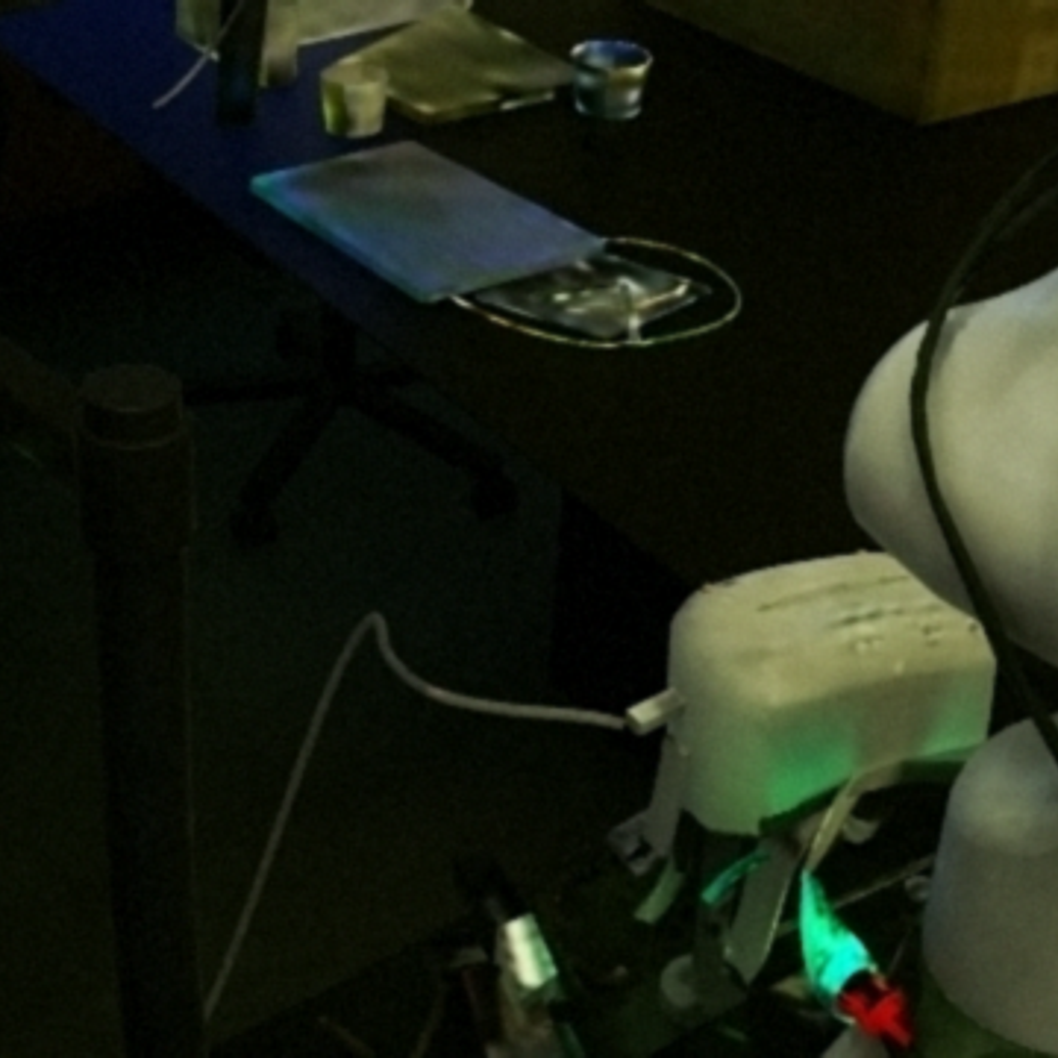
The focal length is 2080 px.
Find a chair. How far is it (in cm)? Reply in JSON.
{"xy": [342, 383], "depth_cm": 300.8}
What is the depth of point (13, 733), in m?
2.484
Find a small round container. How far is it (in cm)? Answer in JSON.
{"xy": [621, 80], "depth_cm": 227.7}
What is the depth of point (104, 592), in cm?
63.9
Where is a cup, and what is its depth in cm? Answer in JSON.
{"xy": [362, 92], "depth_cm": 218.1}
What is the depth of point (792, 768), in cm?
92.3
